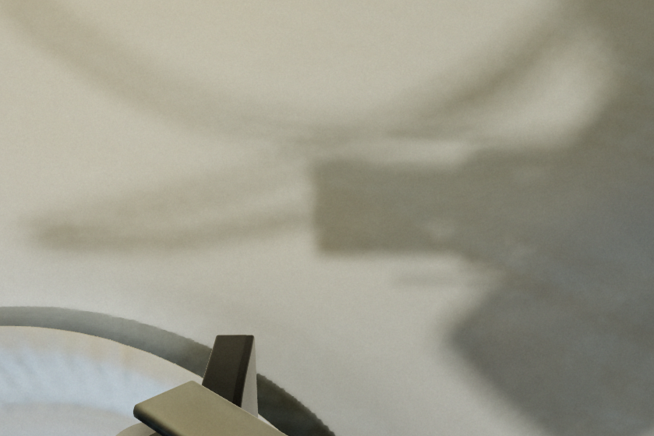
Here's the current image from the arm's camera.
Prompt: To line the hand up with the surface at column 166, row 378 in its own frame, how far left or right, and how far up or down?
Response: You'd move 7.8 centimetres left and 4.8 centimetres down.

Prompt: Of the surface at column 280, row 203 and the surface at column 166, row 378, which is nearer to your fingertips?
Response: Closest is the surface at column 280, row 203.

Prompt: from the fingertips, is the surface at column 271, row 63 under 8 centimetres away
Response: no

